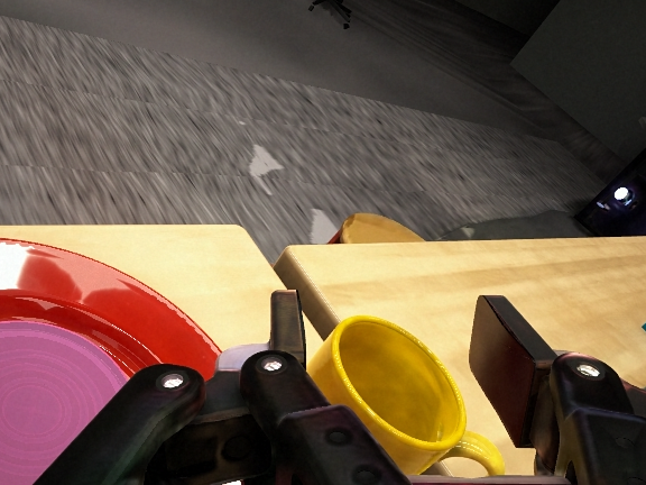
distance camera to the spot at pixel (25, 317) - 34.1 cm
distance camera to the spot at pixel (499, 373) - 14.8 cm
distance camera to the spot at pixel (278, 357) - 11.9 cm
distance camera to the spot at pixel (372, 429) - 30.1 cm
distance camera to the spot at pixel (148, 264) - 44.5 cm
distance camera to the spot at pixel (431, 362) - 36.9 cm
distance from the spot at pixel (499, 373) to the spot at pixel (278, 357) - 5.9 cm
